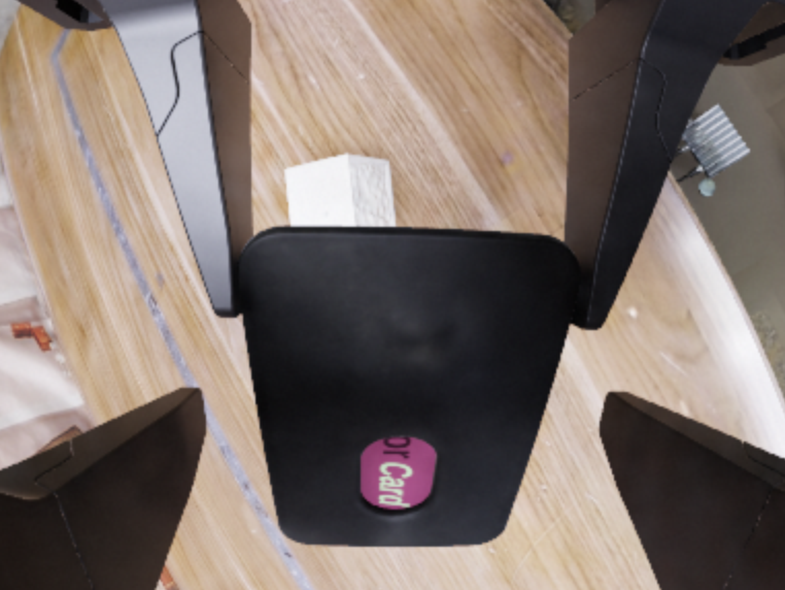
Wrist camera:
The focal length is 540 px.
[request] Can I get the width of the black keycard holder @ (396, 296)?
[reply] 6.4 cm
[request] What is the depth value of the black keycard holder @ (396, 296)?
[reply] 9.8 cm
